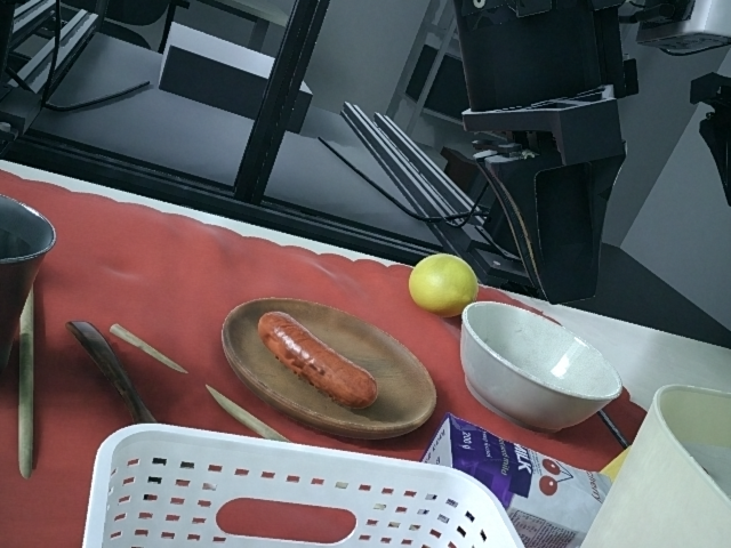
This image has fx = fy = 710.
**What's the distance from my viewpoint to pixel (200, 136)?**
934 mm

**How far back from the white plastic basket located at (186, 445) is the black wire located at (382, 191) along the optical axis?**
776 mm

**What is the distance between the camera and the yellow lemon located at (436, 292)?**
614 mm

**Can you estimate how far the sausage located at (298, 347) is from the black wire located at (382, 191)?**
603 mm

**Can you tell how far the sausage located at (298, 347) is from the camera?**
439 mm

